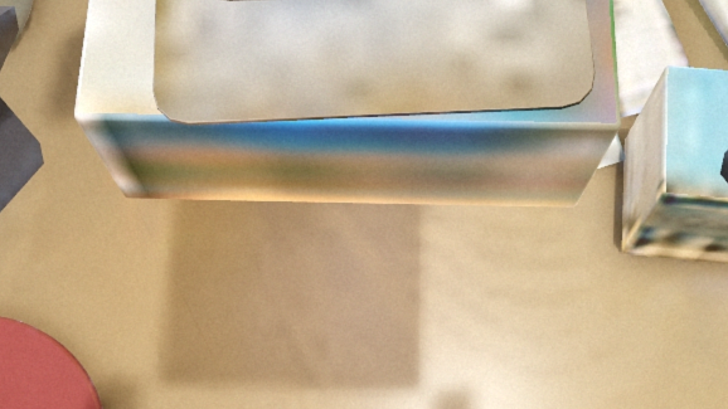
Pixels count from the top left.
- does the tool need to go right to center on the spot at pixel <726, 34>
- Yes
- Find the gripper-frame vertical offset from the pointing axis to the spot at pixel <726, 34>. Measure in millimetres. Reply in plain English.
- The TCP, moving up or down in the end effector's frame to center on the spot at pixel <726, 34>, needs to go 46 millimetres down.
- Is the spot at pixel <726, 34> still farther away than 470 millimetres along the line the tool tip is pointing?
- No
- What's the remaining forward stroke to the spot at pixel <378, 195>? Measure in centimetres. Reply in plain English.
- The gripper's remaining advance to be level with the spot at pixel <378, 195> is 1 centimetre.
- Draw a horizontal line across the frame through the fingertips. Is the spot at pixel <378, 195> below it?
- Yes.
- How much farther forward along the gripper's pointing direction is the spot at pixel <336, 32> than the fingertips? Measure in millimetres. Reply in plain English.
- The approach depth from the fingertips to the spot at pixel <336, 32> is about 6 millimetres.
